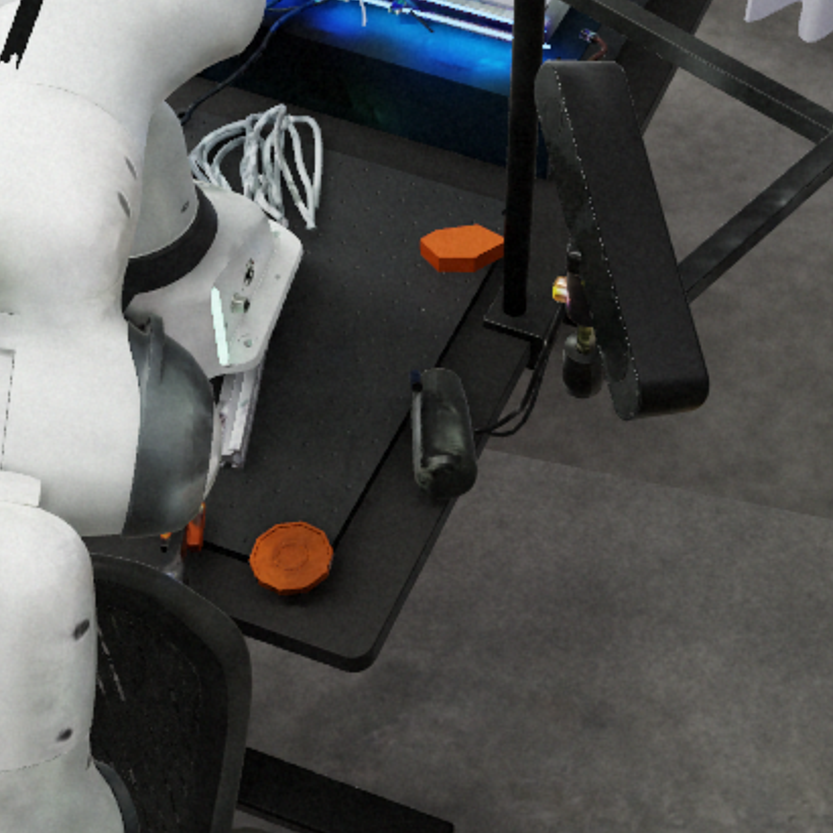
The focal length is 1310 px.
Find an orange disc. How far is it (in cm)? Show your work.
Pixel: (291, 555)
Endpoints: (249, 558), (333, 558)
Size in pixels = 333 - 249 = 84 px
Actual size ≈ 6.4 cm
Distance from the camera = focal length · actual size / size in pixels = 1310 · 6.4 / 84 = 99.8 cm
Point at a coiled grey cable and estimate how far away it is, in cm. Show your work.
Pixel: (281, 122)
Endpoints: (217, 129), (320, 182)
Size in pixels = √((320 - 217)² + (182 - 129)²) = 116 px
Actual size ≈ 12.0 cm
Distance from the camera = focal length · actual size / size in pixels = 1310 · 12.0 / 116 = 135.5 cm
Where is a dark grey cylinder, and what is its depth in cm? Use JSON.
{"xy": [437, 456], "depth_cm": 105.5}
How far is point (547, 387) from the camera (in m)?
2.136
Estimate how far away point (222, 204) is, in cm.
108.4
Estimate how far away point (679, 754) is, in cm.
175.8
